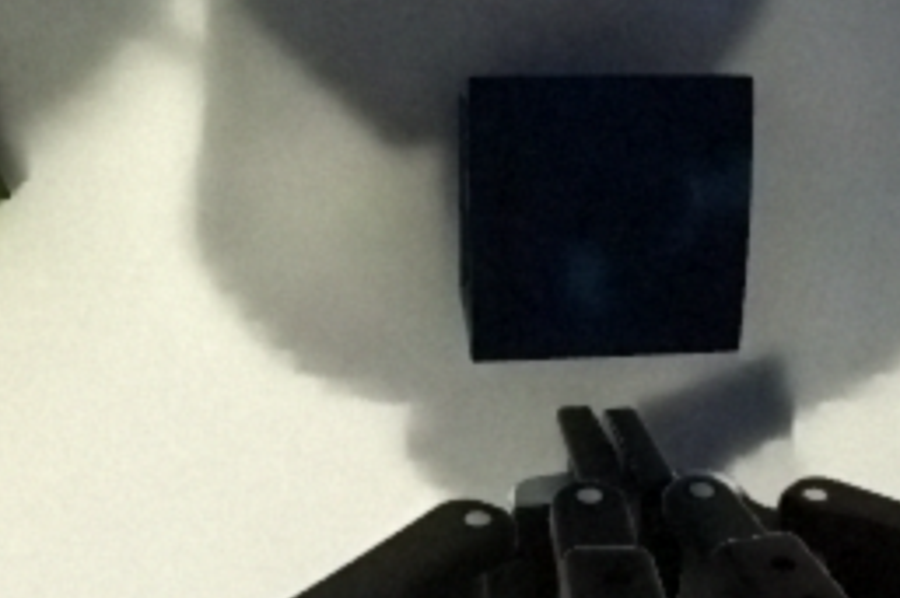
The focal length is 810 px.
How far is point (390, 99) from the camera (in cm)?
19.5
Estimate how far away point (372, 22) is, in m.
0.19
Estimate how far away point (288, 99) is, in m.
0.20
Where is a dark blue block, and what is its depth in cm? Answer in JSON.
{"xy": [628, 159], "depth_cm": 14.7}
